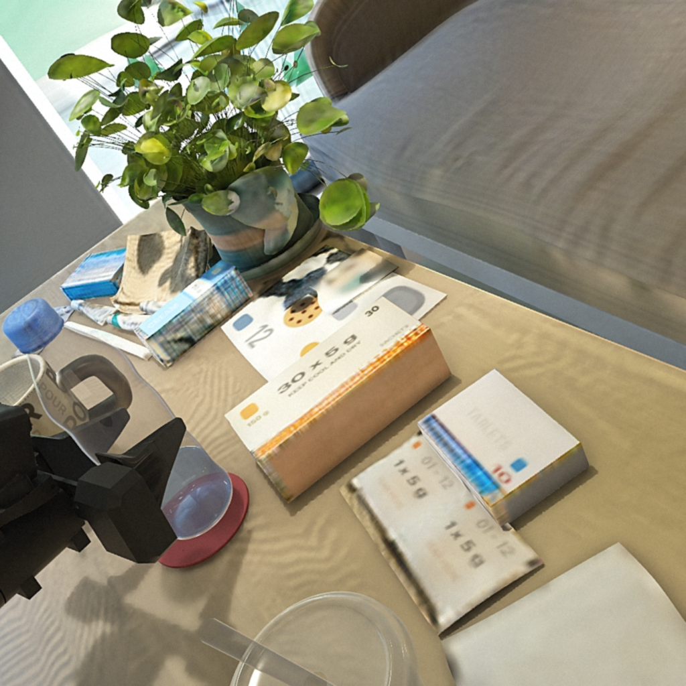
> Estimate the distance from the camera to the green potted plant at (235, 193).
31.2 in
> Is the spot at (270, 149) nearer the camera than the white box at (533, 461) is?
No
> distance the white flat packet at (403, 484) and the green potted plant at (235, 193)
15.3 in
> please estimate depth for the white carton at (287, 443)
22.3 in
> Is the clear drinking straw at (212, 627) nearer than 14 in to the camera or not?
Yes
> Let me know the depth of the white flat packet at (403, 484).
21.4 in
